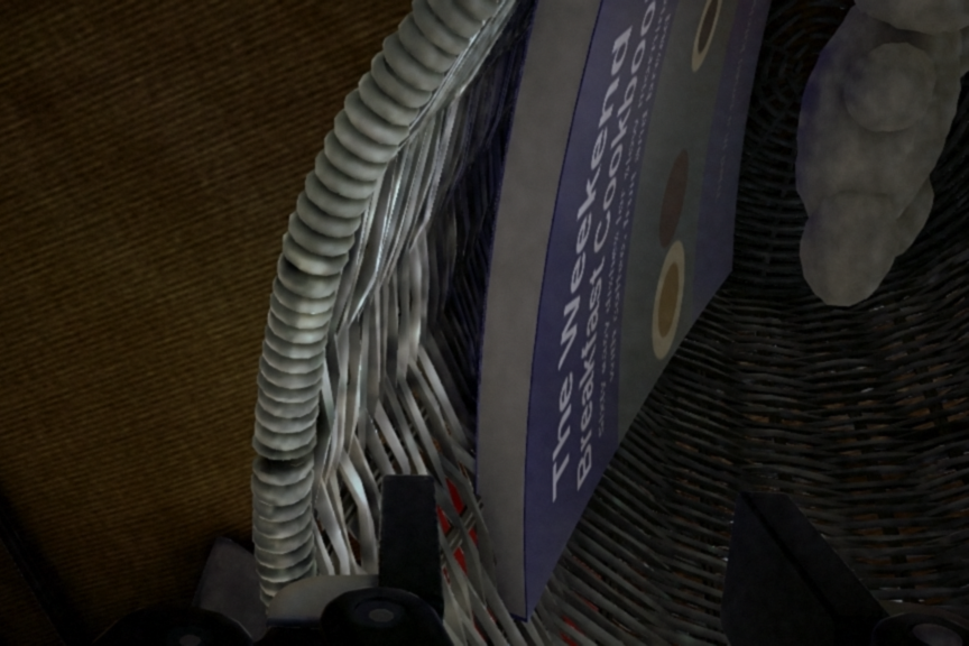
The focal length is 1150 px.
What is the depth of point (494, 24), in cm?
19.1
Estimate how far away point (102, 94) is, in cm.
44.1
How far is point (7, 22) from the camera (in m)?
0.43
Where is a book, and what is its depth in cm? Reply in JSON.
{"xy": [675, 112], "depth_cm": 31.3}
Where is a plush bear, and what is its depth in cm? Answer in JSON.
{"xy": [876, 186], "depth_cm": 35.1}
